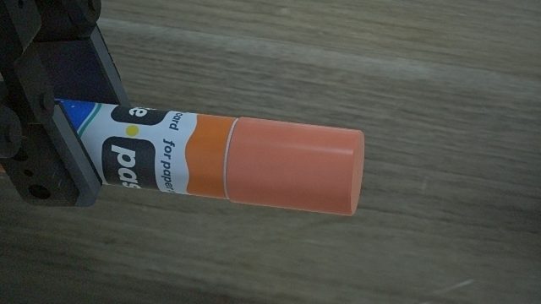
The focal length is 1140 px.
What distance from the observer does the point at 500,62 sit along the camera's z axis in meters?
0.45

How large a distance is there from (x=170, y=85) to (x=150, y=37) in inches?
1.29

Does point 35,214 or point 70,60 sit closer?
point 70,60

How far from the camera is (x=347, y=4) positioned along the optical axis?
19.12 inches

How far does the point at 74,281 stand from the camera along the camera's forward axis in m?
0.39

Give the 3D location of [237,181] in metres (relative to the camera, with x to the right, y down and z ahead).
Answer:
(-0.009, 0.008, 0.321)

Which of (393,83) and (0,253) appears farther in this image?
(393,83)

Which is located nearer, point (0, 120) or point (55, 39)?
point (0, 120)

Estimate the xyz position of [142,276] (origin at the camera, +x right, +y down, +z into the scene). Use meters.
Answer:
(-0.044, 0.043, 0.392)

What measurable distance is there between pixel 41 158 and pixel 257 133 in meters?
0.06

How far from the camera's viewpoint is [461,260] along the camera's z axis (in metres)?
0.39

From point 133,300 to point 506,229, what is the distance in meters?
0.13

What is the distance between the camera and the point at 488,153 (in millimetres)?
419

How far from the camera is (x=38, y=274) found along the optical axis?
397 millimetres

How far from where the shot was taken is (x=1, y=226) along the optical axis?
0.41 m

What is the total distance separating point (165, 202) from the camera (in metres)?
0.41

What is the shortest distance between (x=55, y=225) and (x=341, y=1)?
160mm
